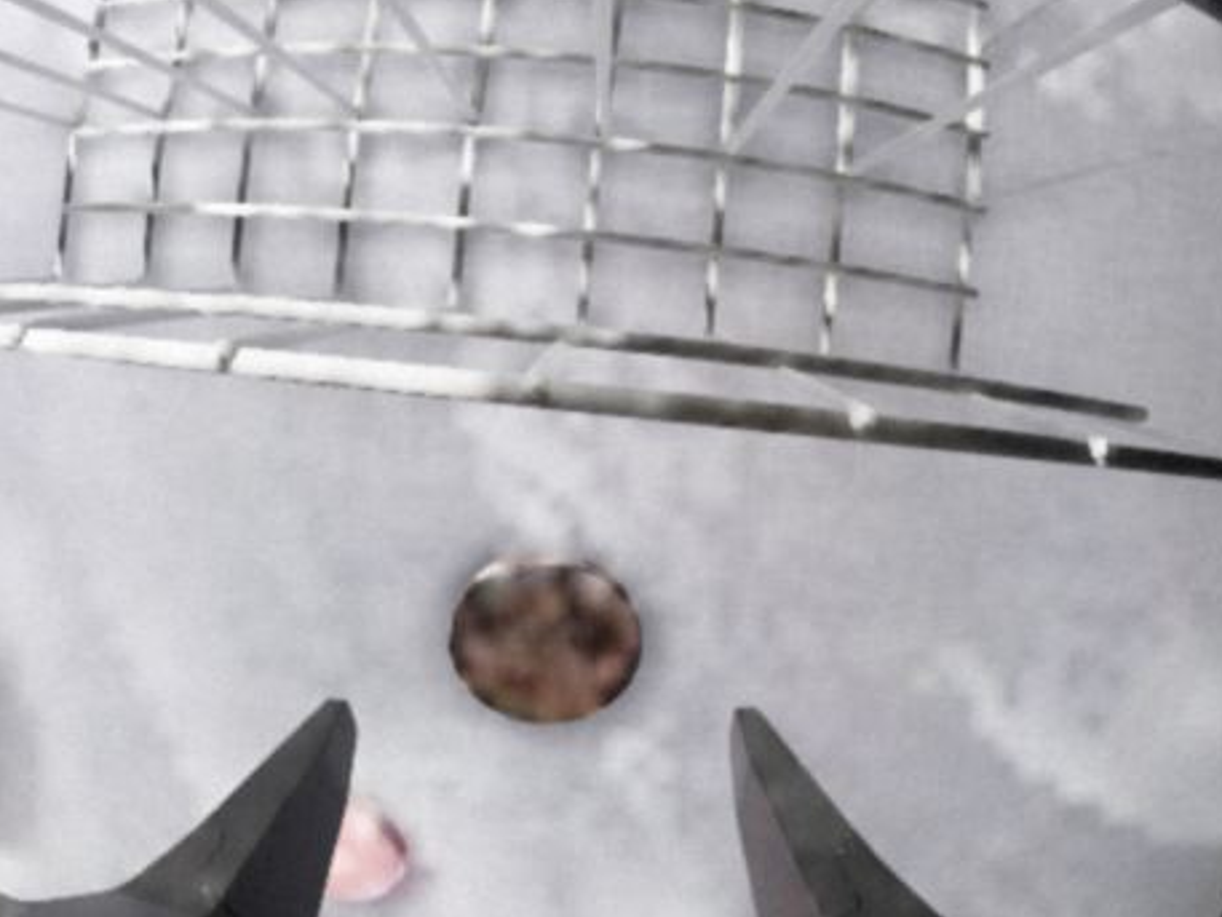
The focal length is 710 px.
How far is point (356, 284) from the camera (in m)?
0.158
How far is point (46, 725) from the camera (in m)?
0.178
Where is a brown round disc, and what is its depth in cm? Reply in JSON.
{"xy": [533, 667], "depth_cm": 16.3}
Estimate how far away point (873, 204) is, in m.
0.155
